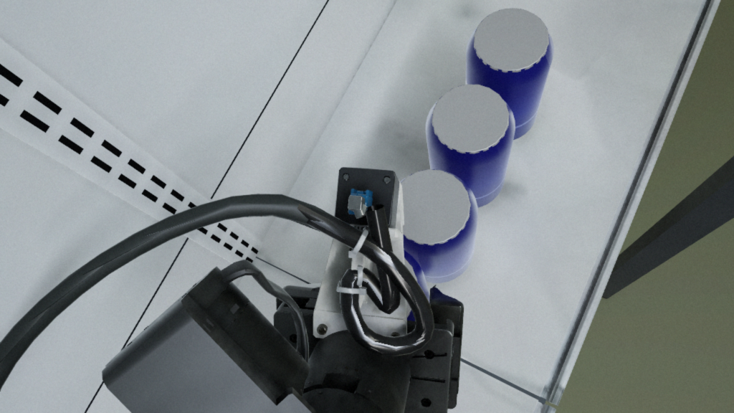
Measure the straight-line distance from the point at 128,385 to the point at 388,193. [millimeters] Format: JSON
=> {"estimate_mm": 149}
What distance separates the point at 128,385 from the camera? [millimeters] Format: JSON
=> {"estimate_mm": 187}
Tell which is farther away: the point at 242,329 or the point at 409,190. Format: JSON
=> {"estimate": "point at 409,190"}
What depth would a depth sensor at the camera report for the point at 102,161? [millimeters] Format: JSON
=> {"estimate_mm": 298}
